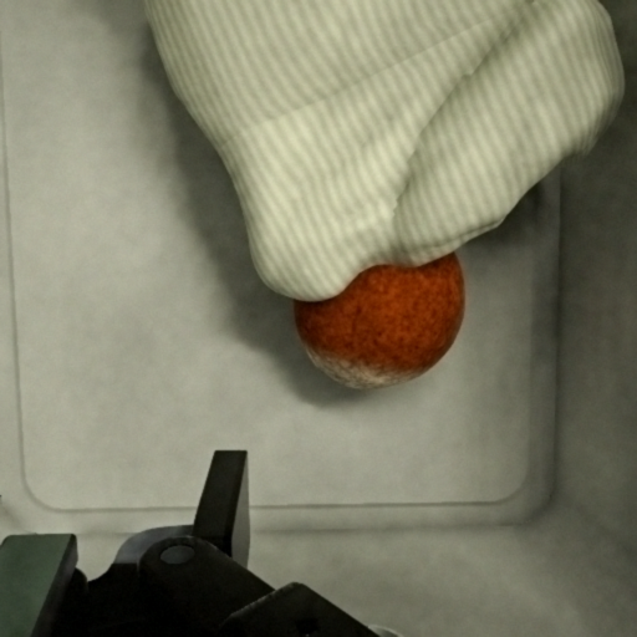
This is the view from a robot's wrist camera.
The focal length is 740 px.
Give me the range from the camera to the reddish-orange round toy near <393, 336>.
28.3 cm.
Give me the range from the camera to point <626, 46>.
27.7 cm.
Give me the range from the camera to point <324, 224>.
26.6 cm.
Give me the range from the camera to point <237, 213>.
34.4 cm.
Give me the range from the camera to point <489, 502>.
35.9 cm.
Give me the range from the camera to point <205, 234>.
34.5 cm.
